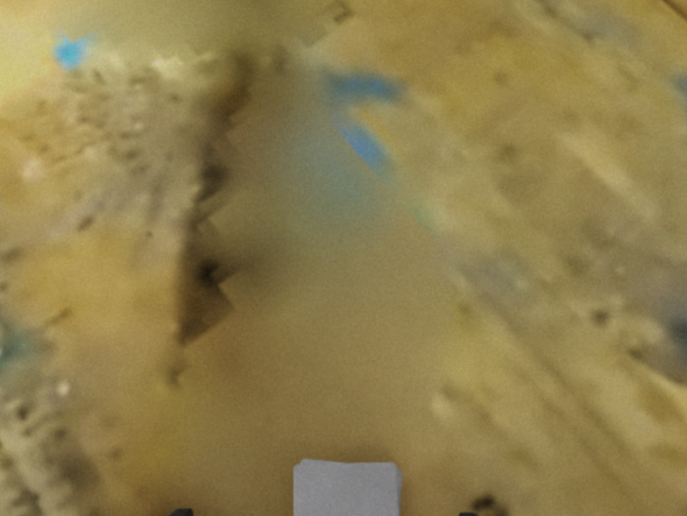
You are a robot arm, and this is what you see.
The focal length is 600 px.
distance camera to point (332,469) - 12.5 cm
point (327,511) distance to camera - 12.2 cm
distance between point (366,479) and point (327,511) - 1.0 cm
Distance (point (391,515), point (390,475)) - 0.8 cm
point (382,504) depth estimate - 12.1 cm
